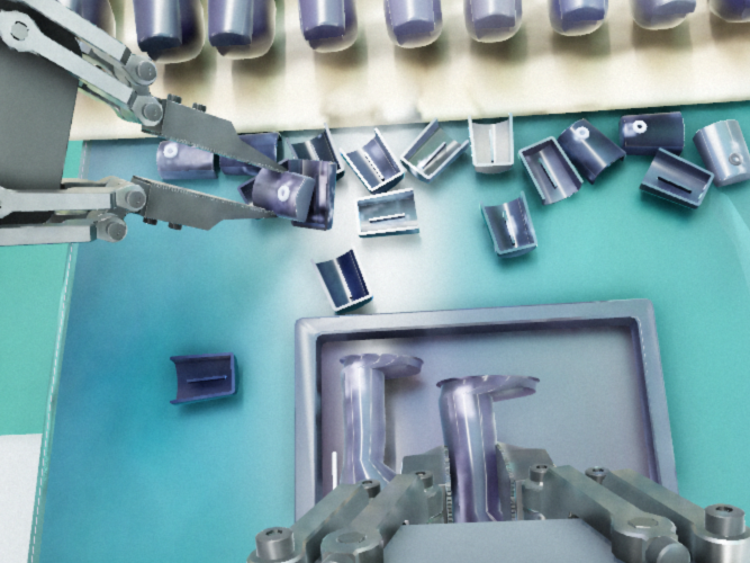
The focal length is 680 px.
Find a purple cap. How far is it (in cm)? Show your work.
Position in the image: (297, 187)
Opposite edges: (276, 214), (287, 171)
Size in the image = √((287 − 276)² + (214 − 171)²) = 44 px
Real size ≈ 1.9 cm
Distance from the camera = focal length × real size ÷ size in the image = 680 × 1.9 ÷ 44 = 29.4 cm
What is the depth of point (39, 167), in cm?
22.6
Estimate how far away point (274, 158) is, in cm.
32.5
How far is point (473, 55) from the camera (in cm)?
34.4
